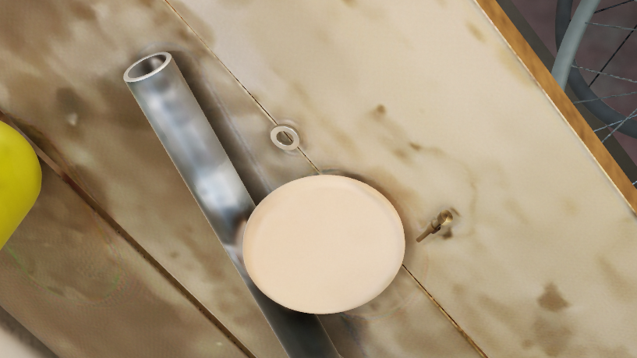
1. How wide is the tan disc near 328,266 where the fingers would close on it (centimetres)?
8.8 cm.
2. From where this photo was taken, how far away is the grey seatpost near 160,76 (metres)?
0.576 m.
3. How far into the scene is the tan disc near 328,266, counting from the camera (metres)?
0.632 m.
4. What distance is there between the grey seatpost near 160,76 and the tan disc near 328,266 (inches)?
5.5 in.
